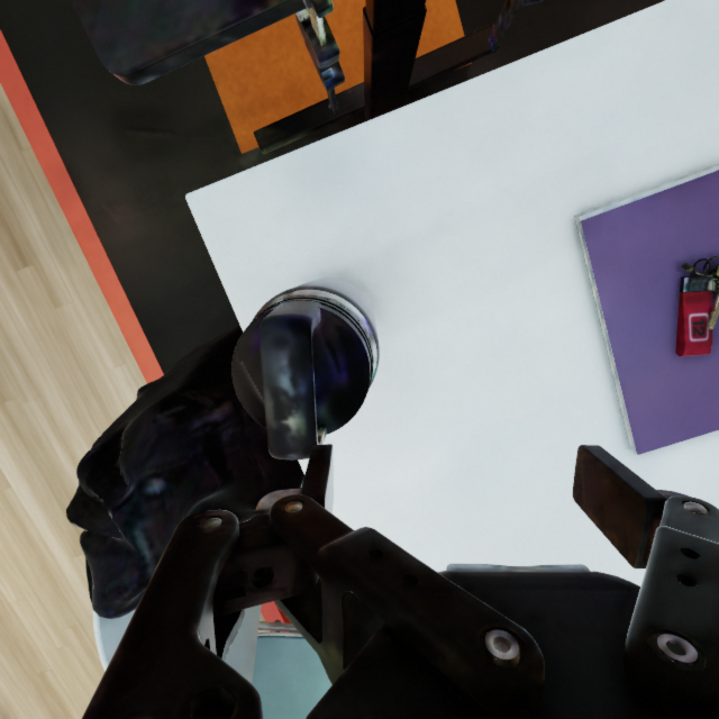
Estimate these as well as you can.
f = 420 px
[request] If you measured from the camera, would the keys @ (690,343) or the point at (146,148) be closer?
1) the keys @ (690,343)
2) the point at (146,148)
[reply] 1
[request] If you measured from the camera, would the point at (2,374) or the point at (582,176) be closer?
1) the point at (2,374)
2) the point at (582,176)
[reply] 2
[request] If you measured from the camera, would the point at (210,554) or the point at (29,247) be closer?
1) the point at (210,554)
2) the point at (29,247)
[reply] 1
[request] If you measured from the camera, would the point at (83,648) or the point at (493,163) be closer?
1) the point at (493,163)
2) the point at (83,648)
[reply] 1
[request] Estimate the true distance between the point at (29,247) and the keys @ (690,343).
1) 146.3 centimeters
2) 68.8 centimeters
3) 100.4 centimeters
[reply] 1
